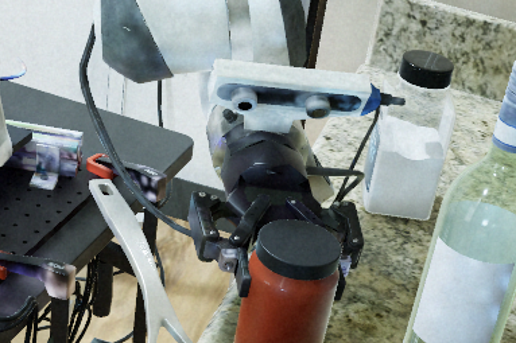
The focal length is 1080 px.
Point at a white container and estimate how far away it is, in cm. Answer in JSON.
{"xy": [403, 184], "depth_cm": 114.5}
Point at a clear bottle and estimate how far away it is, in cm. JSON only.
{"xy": [472, 238], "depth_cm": 79.1}
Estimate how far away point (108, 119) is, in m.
1.469
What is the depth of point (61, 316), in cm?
113.4
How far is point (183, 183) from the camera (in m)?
2.772
